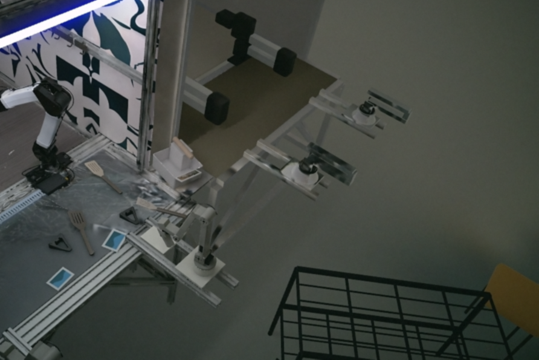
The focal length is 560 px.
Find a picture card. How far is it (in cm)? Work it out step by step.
Location: (67, 275)
Edges: (52, 286), (68, 270)
Span in the image = sqrt((68 - 52)**2 + (286 - 270)**2) = 23 px
True span ~ 8.2 cm
Depth = focal length * true span / span in the image = 560 * 8.2 / 23 = 199.7 cm
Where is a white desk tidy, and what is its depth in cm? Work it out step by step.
Location: (179, 175)
Edges: (163, 150), (191, 181)
Span in the image = sqrt((191 - 163)**2 + (181 - 150)**2) = 42 px
True span ~ 18.9 cm
Depth = focal length * true span / span in the image = 560 * 18.9 / 42 = 252.0 cm
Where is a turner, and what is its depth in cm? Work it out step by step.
Location: (141, 202)
Edges: (137, 200), (184, 218)
Span in the image = sqrt((184 - 137)**2 + (218 - 200)**2) = 50 px
True span ~ 20.5 cm
Depth = focal length * true span / span in the image = 560 * 20.5 / 50 = 229.6 cm
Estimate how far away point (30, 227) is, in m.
2.113
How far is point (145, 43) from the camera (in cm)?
199.5
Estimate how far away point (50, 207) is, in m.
2.189
